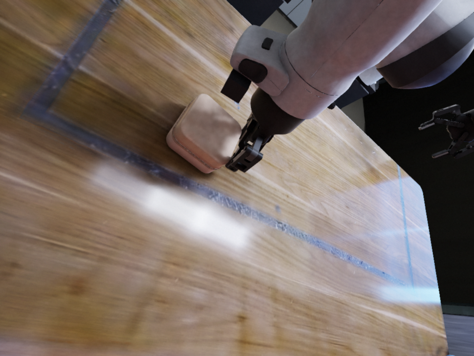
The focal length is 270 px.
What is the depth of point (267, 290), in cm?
47.1
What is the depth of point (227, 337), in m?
0.400
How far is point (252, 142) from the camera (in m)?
0.395
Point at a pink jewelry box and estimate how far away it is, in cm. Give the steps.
Pixel: (200, 140)
Edges: (180, 114), (232, 154)
Size in the image = √((232 − 180)² + (154 − 114)²) = 66 px
Physical size ≈ 10.3 cm
Depth = focal length × physical size ÷ size in the image = 270 × 10.3 ÷ 66 = 42.1 cm
